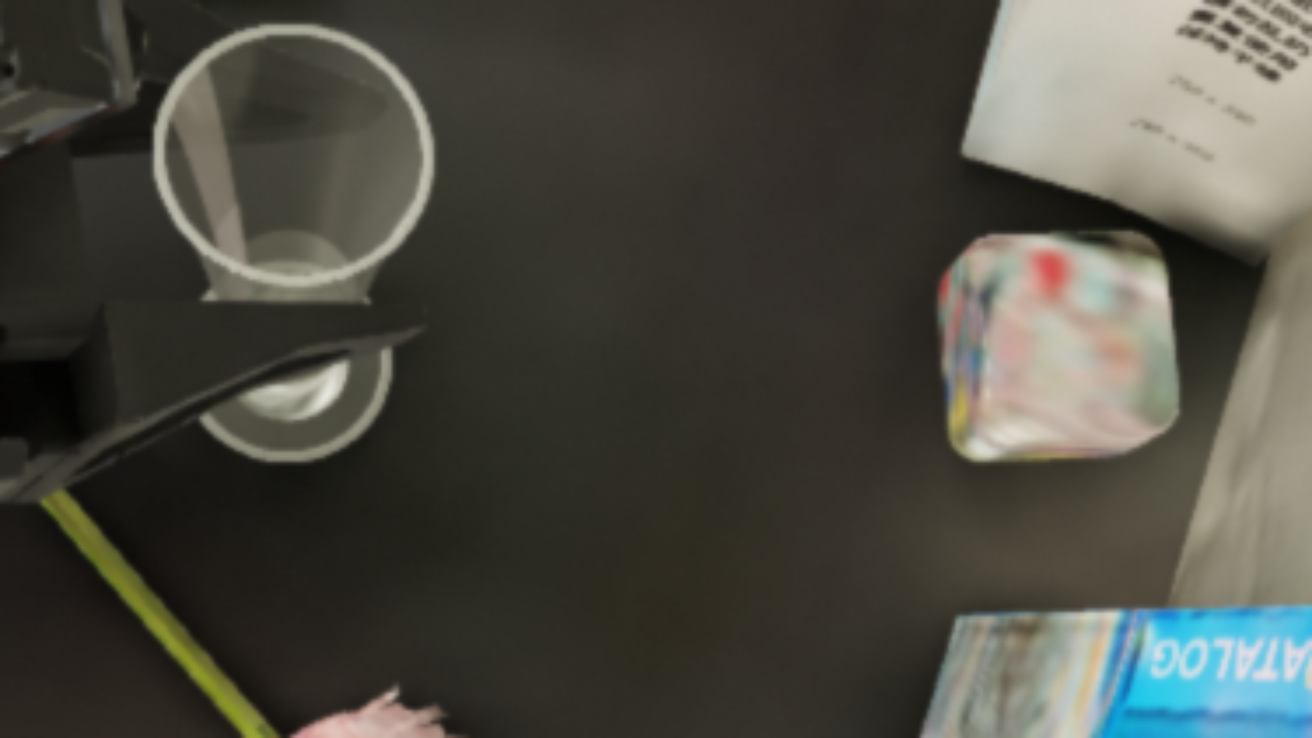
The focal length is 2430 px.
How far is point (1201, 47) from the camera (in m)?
0.501
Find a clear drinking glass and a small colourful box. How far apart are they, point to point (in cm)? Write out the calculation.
Clear drinking glass: pixel (243, 169), depth ≈ 47.1 cm
Small colourful box: pixel (1068, 323), depth ≈ 54.4 cm
Difference in the image plane ≈ 17.3 cm
Depth difference = 54.4 - 47.1 = 7.3 cm
Straight-line distance = sqrt(difference in the image plane^2 + depth difference^2) = sqrt(17.3^2 + 7.3^2) = 18.8 cm
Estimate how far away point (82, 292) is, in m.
0.399
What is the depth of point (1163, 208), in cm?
58.4
